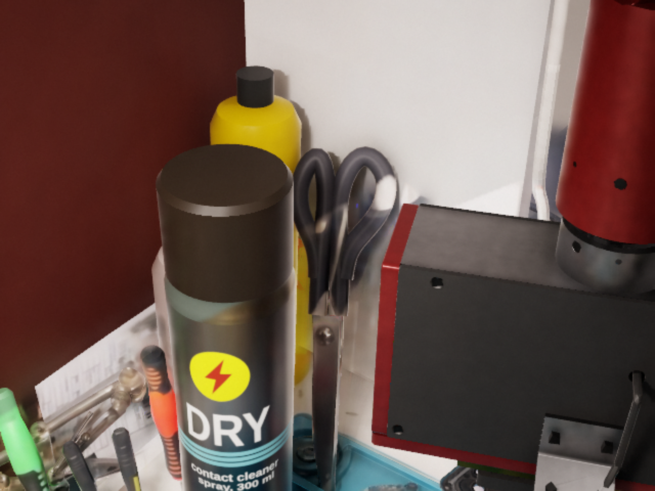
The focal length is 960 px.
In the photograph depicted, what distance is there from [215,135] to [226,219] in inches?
6.57

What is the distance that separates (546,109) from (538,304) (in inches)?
4.89

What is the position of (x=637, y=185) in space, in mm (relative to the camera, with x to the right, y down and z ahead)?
(91, -18, 285)

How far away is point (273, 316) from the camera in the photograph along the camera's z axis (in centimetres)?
39.2

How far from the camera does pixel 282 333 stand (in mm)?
403

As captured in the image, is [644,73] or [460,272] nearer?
[644,73]

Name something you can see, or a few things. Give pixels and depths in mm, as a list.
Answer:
- spray can [220, 403]: 406 mm
- dark grey tool handle [85, 479]: 456 mm
- large scissors [341, 254]: 522 mm

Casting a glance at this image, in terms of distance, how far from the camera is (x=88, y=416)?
47.3cm

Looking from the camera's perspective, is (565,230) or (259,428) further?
(259,428)

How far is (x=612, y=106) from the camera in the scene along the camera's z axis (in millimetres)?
277

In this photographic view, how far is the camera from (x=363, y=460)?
55.7 cm

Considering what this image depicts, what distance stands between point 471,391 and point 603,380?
4.5 cm

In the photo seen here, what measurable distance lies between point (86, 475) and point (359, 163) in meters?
0.212

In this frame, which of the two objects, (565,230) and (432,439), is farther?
(432,439)

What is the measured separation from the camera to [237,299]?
0.379m

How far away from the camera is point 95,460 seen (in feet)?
1.585

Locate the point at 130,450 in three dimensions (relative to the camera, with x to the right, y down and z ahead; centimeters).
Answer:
(-9.5, 9.9, 46.6)

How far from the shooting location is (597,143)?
0.286 m
